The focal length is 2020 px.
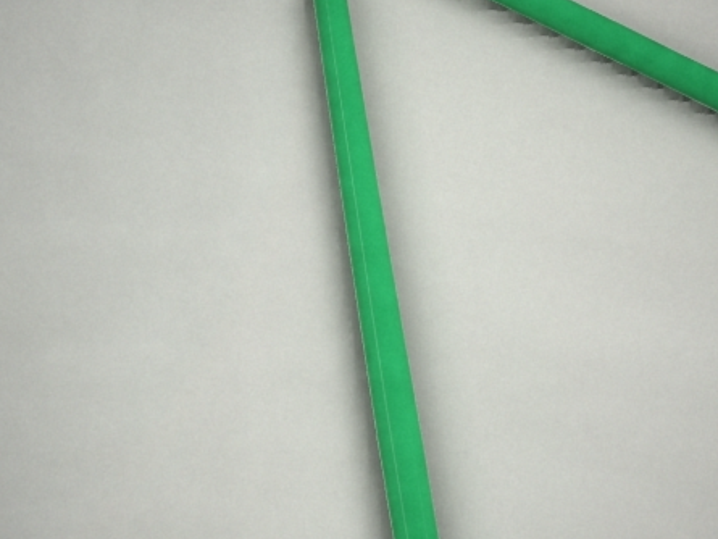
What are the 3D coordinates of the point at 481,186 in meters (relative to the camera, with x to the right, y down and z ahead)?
(0.026, -0.018, 0.431)

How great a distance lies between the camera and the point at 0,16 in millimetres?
460

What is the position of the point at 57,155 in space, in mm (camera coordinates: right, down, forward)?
(-65, -25, 437)

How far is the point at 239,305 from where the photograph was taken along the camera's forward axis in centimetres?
41.4

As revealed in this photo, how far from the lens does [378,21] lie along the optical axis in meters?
0.457

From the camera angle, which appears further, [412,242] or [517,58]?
[517,58]

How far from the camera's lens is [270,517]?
0.387 meters

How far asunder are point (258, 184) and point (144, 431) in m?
0.064

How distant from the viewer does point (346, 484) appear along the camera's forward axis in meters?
0.390

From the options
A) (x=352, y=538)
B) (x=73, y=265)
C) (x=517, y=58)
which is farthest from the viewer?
(x=517, y=58)

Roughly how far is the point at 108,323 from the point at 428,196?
0.240ft

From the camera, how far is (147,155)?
0.437 metres

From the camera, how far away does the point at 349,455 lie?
0.394m

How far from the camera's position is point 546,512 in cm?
38.6

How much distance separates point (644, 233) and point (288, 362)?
3.16 inches

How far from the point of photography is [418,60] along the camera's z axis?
451mm

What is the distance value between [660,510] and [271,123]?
0.402 ft

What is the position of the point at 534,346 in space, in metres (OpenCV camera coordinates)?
(0.036, 0.015, 0.408)

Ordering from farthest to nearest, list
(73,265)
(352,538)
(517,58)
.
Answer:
(517,58) → (73,265) → (352,538)

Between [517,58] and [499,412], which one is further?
[517,58]

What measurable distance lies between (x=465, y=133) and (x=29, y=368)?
0.107 m

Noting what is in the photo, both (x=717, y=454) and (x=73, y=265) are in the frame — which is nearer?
(x=717, y=454)

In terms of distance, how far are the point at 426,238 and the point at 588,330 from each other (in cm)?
4.0
